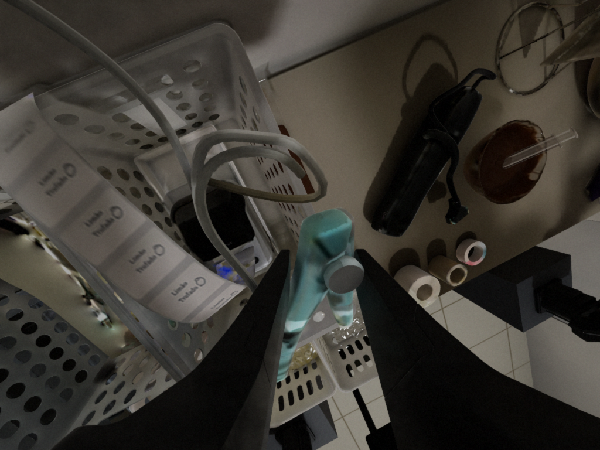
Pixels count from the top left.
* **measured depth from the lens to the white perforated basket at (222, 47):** 17 cm
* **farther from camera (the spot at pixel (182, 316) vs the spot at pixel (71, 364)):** The spot at pixel (71, 364)
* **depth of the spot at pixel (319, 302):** 10 cm
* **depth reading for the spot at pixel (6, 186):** 13 cm
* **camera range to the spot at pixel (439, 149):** 29 cm
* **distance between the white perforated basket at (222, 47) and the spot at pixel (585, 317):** 68 cm
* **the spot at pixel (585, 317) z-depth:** 38 cm
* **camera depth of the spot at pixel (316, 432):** 44 cm
